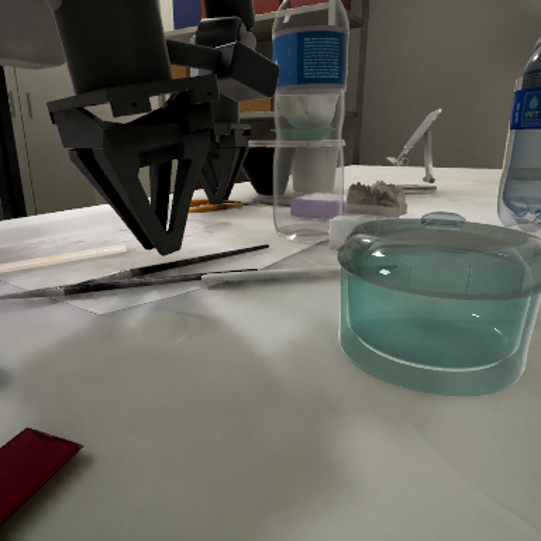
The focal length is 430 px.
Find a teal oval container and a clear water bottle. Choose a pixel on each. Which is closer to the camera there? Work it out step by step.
Teal oval container: pixel (462, 354), depth ≈ 14.6 cm
Clear water bottle: pixel (307, 168), depth ≈ 35.2 cm
Compare the depths: 14.6 < 35.2
Answer: teal oval container
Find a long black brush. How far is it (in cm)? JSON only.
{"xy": [68, 290], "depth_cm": 25.1}
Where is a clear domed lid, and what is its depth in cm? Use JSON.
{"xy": [447, 272], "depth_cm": 13.8}
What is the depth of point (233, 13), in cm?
54.2
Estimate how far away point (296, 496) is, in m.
0.11
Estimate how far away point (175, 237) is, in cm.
28.1
